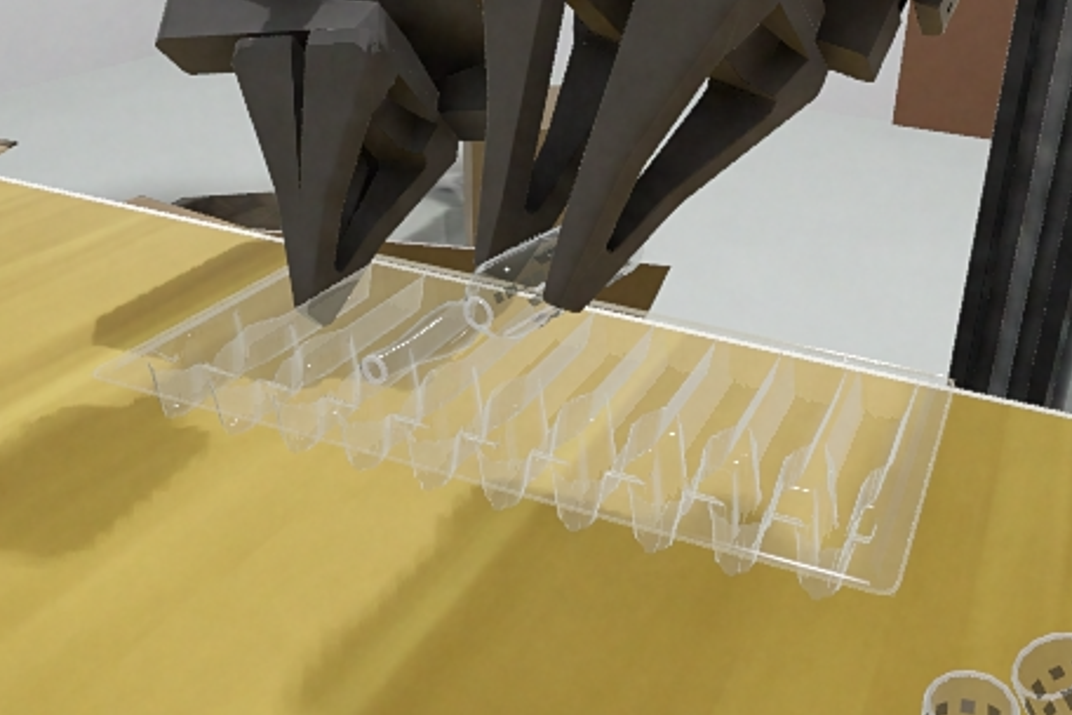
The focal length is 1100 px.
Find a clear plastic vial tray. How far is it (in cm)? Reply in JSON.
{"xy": [812, 462], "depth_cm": 24.7}
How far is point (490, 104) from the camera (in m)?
0.22
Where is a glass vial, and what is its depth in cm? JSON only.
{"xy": [518, 304], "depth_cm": 21.4}
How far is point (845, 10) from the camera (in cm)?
23.2
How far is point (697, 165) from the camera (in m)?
0.23
